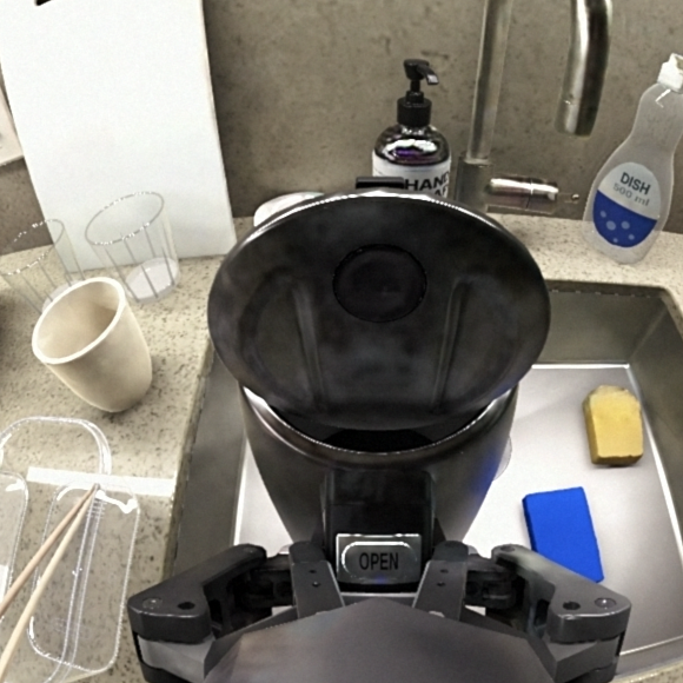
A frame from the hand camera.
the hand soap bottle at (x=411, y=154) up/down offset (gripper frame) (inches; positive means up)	10.6
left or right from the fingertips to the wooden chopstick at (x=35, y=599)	left
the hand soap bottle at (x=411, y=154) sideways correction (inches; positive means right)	1.2
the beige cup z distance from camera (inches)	13.9
